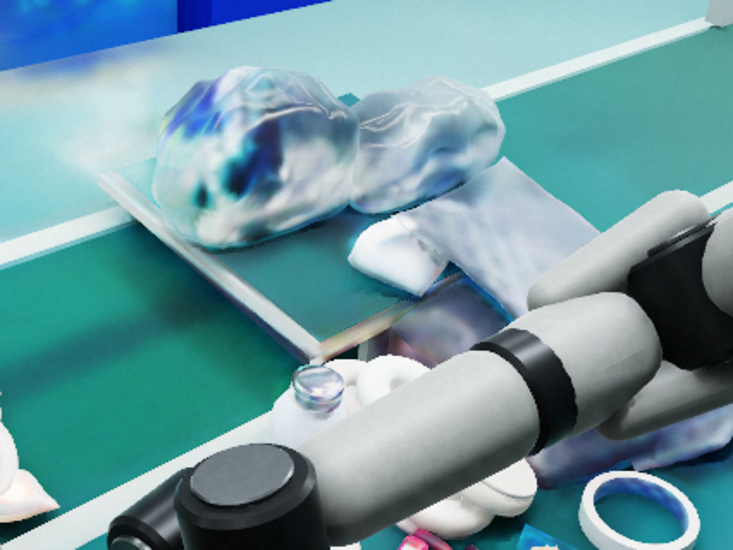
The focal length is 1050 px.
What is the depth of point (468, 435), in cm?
49.3
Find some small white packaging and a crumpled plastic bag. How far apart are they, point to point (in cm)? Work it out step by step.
Small white packaging: pixel (415, 270), depth ≈ 102.6 cm
Crumpled plastic bag: pixel (300, 174), depth ≈ 107.1 cm
Gap in the image plane ≈ 15.0 cm
Depth gap = 107.1 - 102.6 = 4.5 cm
Total distance = √(gap in the image plane² + depth gap²) = √(15.0² + 4.5²) = 15.7 cm
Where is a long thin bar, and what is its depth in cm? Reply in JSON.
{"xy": [209, 265], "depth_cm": 105.7}
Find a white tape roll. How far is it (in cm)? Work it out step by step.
Location: (634, 483)
Edge pixels: (580, 510), (694, 510)
Size in the image = 694 - 580 = 114 px
True size ≈ 9.4 cm
Distance = focal length · true size / size in the image = 1050 · 9.4 / 114 = 86.6 cm
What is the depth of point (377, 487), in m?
0.47
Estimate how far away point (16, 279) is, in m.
1.14
